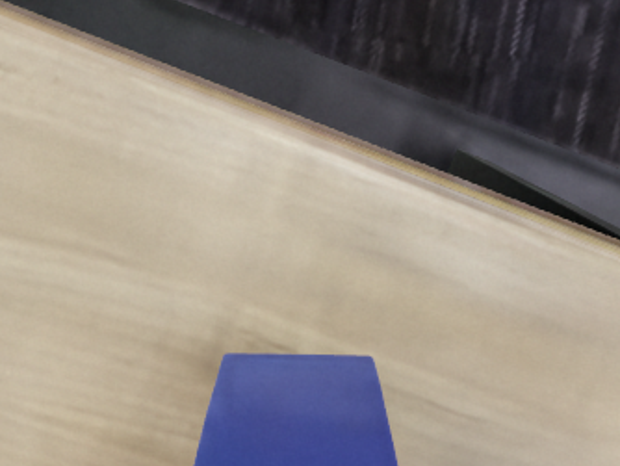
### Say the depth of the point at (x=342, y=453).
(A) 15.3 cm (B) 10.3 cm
A

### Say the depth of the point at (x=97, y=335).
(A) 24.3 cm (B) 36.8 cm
A

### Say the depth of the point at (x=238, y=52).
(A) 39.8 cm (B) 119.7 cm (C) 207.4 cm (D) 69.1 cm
B

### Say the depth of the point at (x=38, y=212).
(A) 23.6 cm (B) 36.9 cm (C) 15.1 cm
A

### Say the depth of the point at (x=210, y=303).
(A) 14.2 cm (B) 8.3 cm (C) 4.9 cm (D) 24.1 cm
D

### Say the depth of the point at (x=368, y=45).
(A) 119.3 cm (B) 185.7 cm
A

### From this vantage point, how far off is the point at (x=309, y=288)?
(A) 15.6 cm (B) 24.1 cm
B

